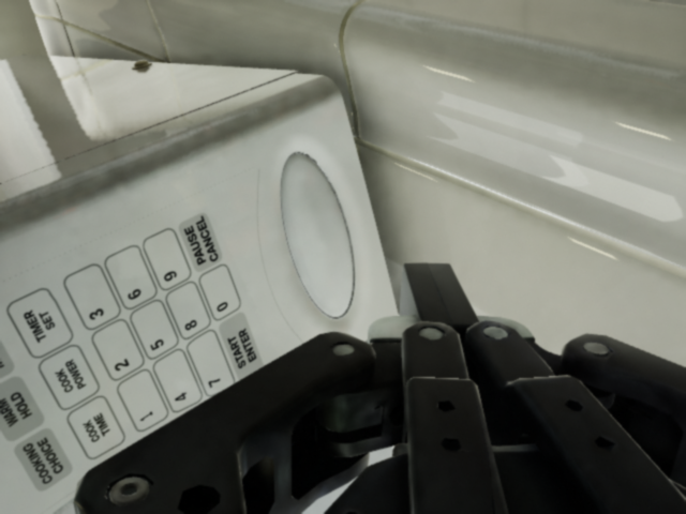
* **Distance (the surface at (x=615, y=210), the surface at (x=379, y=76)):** 4 inches
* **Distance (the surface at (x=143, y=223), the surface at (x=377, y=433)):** 4 inches
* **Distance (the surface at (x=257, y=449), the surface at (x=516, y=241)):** 6 inches
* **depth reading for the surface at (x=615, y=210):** 7 inches
